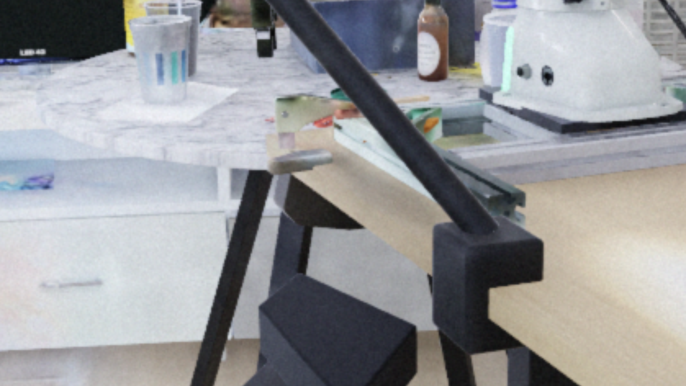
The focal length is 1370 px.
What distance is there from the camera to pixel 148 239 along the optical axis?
278.0 centimetres

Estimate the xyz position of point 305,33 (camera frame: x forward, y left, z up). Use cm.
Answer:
(117.0, 3.2, 13.6)

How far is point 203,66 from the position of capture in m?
2.350

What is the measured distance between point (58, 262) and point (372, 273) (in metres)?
0.645

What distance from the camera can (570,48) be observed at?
1488 mm

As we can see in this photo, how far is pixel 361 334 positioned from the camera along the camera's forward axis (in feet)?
4.151

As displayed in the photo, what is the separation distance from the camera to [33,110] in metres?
2.686

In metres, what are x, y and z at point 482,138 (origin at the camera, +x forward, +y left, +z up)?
(1.611, -0.163, 0.064)

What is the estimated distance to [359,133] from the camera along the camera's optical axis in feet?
5.017

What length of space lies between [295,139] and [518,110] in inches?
10.46

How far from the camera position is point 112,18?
114.58 inches

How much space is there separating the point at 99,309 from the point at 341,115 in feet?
4.584

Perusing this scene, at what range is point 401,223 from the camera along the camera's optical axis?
1.300 metres

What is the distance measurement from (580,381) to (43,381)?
6.864 ft
